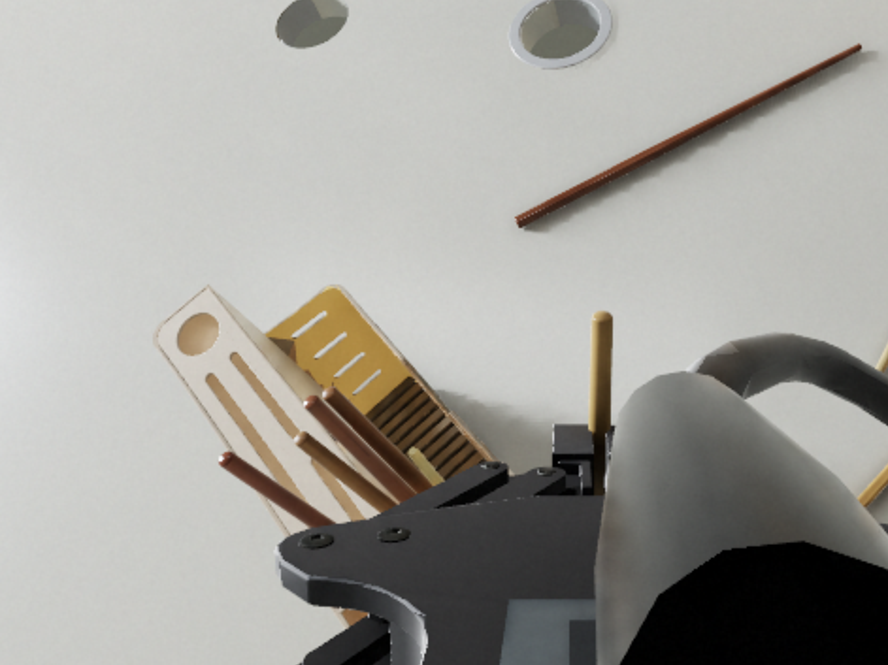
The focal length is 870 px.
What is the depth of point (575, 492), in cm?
15.4
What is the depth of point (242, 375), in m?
0.343
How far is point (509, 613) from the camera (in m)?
0.098
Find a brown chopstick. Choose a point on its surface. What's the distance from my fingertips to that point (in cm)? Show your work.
Where the fingertips would meet: pixel (598, 460), depth: about 18.7 cm
Brown chopstick: pixel (530, 215), depth: about 54.5 cm
Ahead = object depth - fingertip depth = 54.5 - 18.7 = 35.8 cm
Right of the fingertips: about -3.0 cm
Down from the fingertips: about -10.4 cm
Total distance = sqrt(ahead^2 + right^2 + down^2) = sqrt(35.8^2 + (-3.0)^2 + (-10.4)^2) = 37.4 cm
